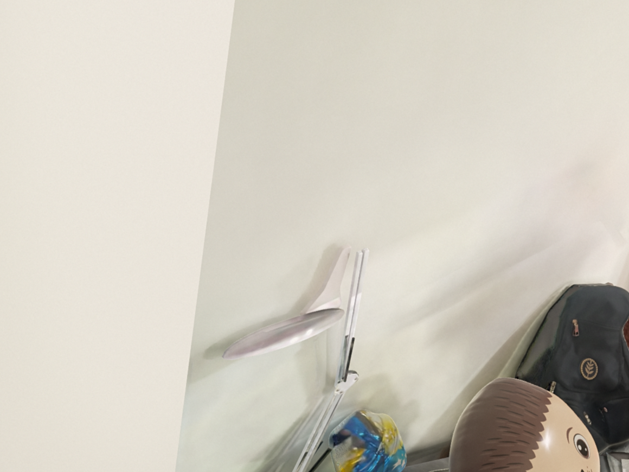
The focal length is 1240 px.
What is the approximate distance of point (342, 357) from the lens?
2578 millimetres

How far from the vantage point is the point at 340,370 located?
8.543 feet

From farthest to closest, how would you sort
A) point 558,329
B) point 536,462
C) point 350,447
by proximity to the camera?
point 558,329 → point 350,447 → point 536,462

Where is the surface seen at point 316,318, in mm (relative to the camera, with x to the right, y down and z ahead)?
(4, 161, 2432)

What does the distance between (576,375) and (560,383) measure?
51 mm

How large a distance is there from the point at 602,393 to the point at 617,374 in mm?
72

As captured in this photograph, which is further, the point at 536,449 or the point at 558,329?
the point at 558,329

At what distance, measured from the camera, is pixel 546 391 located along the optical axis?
2.48m

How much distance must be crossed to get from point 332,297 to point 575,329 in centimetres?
73.8

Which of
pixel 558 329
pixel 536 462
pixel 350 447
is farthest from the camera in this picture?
pixel 558 329

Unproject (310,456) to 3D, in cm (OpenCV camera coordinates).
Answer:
(-0.8, 47.7, 268.7)

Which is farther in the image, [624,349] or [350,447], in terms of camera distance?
[624,349]

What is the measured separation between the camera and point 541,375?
2.91 m

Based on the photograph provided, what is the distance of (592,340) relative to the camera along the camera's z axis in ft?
9.67

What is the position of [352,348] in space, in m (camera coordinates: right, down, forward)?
(0.078, 0.229, 2.545)

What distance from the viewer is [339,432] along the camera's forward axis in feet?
8.84

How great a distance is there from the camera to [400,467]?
274.1 cm

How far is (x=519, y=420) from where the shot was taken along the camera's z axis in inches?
93.94

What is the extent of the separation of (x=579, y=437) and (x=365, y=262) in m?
0.55

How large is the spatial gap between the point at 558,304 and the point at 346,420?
23.48 inches

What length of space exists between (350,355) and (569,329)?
0.62 metres

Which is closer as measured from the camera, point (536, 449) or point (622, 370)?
point (536, 449)

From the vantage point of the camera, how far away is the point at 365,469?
8.793 feet
